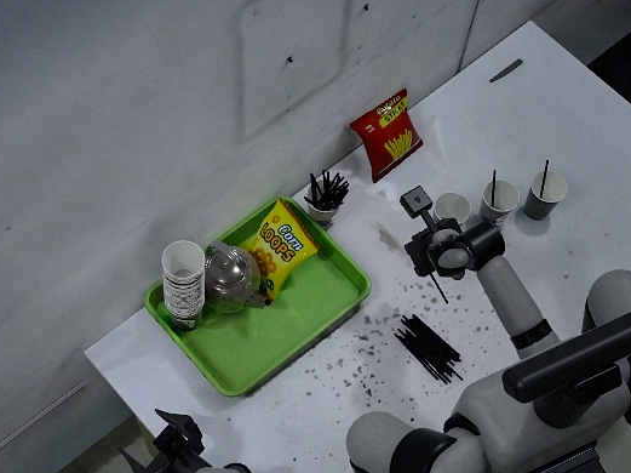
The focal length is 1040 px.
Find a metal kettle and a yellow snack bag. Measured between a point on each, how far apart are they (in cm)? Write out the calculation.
Metal kettle: pixel (213, 300), depth ≈ 191.2 cm
Yellow snack bag: pixel (275, 234), depth ≈ 194.5 cm
Difference in the image plane ≈ 16.9 cm
Depth difference = 194.5 - 191.2 = 3.3 cm
Straight-line distance = √(difference in the image plane² + depth difference²) = √(16.9² + 3.3²) = 17.2 cm
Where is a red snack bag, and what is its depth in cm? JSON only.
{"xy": [385, 153], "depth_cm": 204.3}
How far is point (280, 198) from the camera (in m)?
1.961
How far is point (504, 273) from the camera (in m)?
1.607
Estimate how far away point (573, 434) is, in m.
1.247
